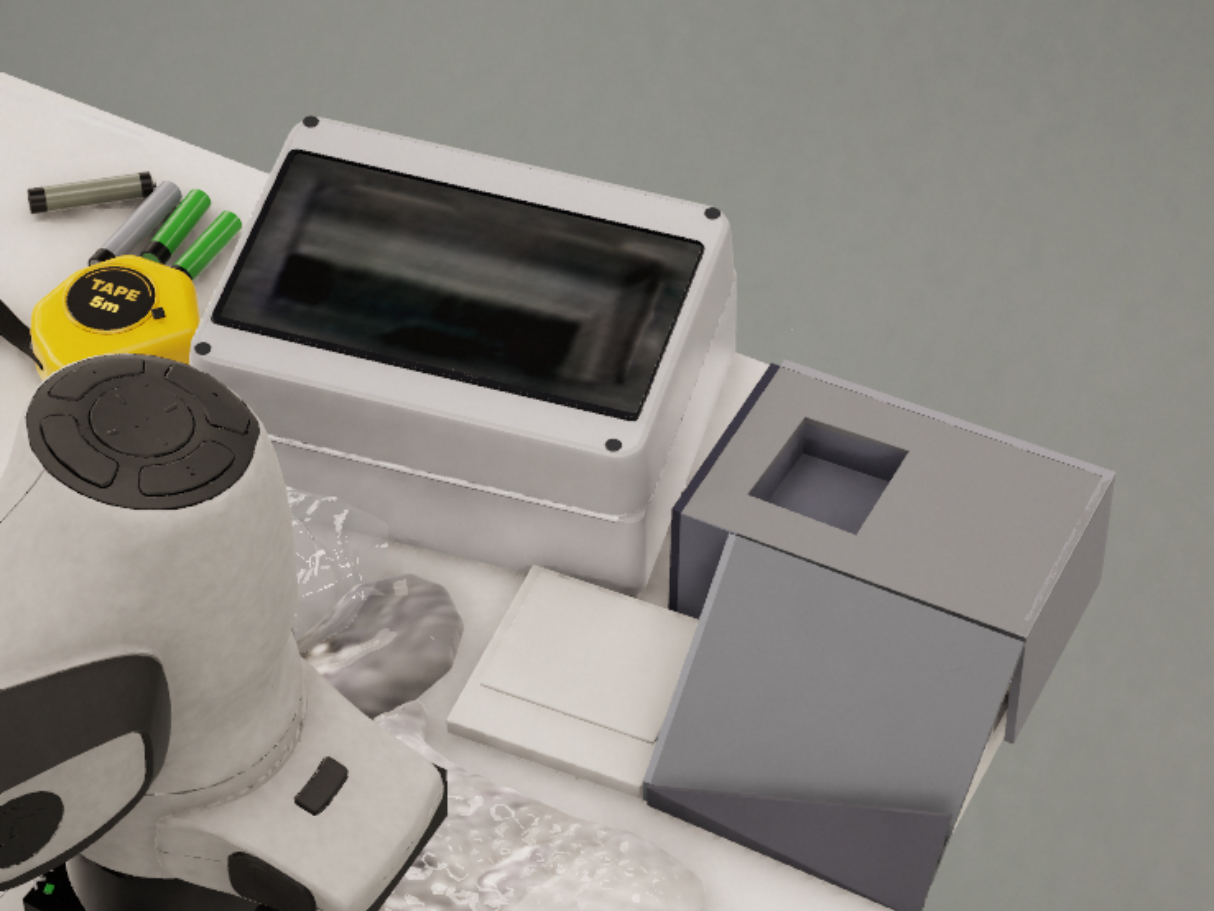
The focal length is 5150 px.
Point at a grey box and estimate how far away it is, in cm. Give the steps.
Pixel: (877, 624)
Opposite edges: (755, 851), (942, 412)
Size in the image = sqrt((942 - 755)^2 + (851 - 412)^2) = 477 px
True size ≈ 19.1 cm
Distance = focal length * true size / size in the image = 5150 * 19.1 / 477 = 206.2 cm
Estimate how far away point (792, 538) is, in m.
1.96
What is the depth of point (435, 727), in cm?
197.8
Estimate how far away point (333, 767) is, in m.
1.65
